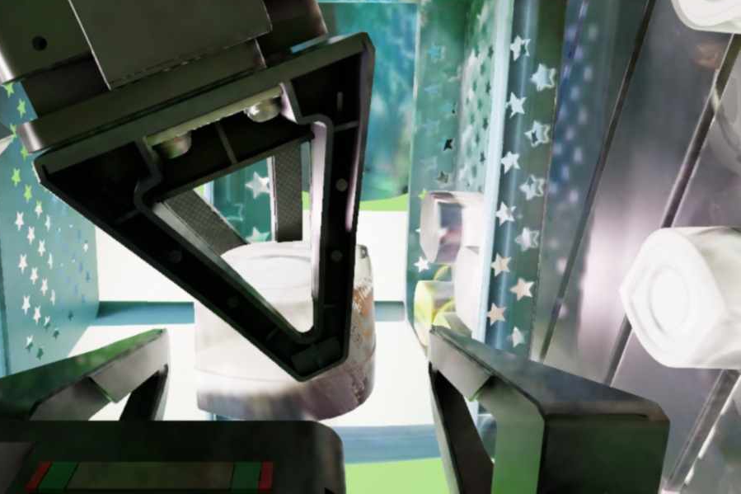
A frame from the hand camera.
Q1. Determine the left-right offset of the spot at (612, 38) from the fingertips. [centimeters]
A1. Right 17.2 cm.

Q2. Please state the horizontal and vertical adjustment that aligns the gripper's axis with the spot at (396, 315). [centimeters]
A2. Right 7.1 cm / down 14.9 cm.

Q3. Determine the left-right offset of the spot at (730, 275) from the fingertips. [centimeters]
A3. Right 14.9 cm.

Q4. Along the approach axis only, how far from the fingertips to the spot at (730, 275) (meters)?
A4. 0.035 m.

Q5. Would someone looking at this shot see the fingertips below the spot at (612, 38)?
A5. Yes.

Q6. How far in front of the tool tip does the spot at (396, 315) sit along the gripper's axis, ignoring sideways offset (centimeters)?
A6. 29.8 cm.

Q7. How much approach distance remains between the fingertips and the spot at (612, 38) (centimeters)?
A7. 18.9 cm.

